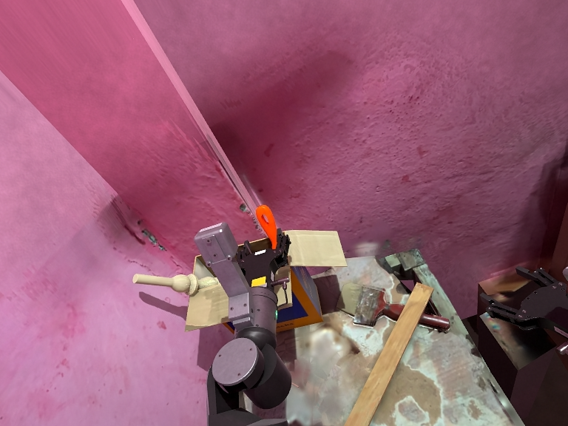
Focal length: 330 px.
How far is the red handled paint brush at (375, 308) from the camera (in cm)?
73.7
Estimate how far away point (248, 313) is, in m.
0.429
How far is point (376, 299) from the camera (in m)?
0.761
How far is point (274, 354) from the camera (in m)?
0.410
